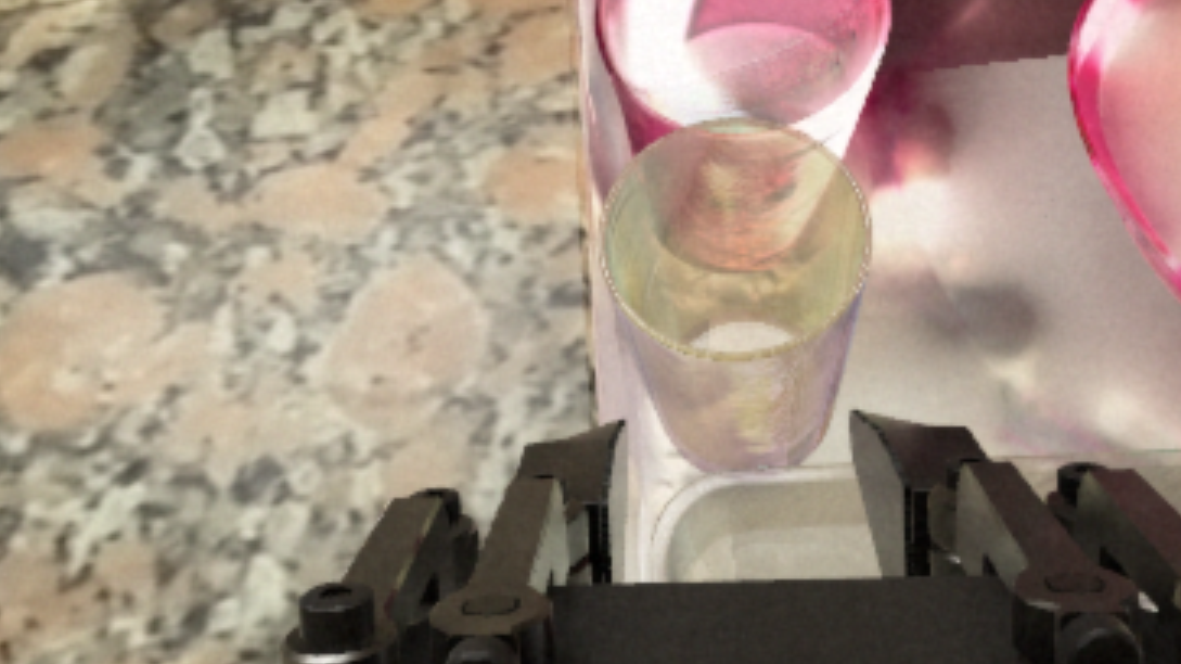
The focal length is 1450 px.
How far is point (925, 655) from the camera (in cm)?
13.1
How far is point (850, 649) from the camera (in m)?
0.132
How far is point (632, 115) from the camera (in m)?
0.410
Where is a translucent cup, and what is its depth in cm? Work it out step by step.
Position in the image: (720, 369)
Edge pixels: (608, 294), (861, 294)
Apparent span = 861 - 608 = 253 px
Real span ≈ 6.1 cm
Depth = focal length × real span / apparent span = 1450 × 6.1 / 253 = 35.0 cm
